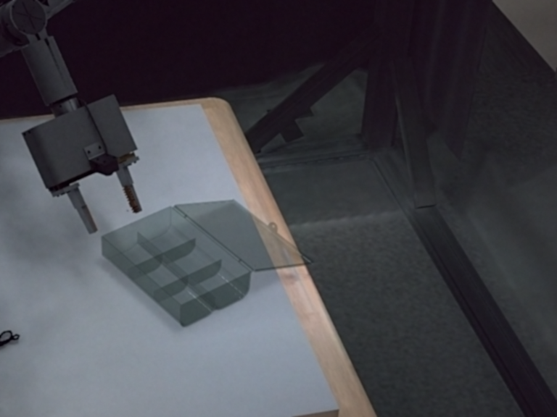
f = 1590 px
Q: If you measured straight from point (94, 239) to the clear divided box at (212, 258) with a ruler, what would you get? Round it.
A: 0.2m
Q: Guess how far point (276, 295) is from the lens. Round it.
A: 2.2m
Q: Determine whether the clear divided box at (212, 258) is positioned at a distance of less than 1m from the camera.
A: no
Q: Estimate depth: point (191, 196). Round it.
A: 2.3m
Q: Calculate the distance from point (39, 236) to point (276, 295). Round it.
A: 0.4m
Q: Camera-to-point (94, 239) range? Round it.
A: 2.3m
